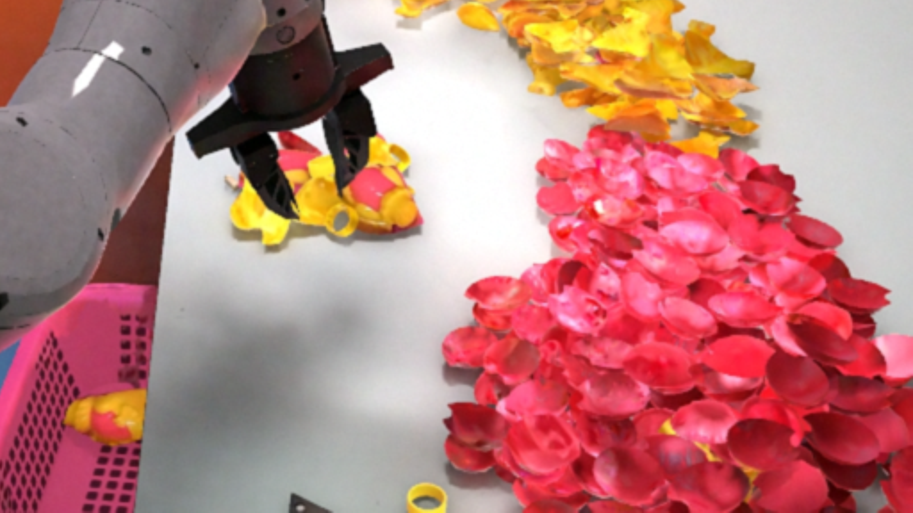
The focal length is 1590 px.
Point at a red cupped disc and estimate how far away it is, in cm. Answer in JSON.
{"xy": [803, 383], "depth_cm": 100.8}
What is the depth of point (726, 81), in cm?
141.6
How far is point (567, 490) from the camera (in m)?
1.003
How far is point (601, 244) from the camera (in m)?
1.124
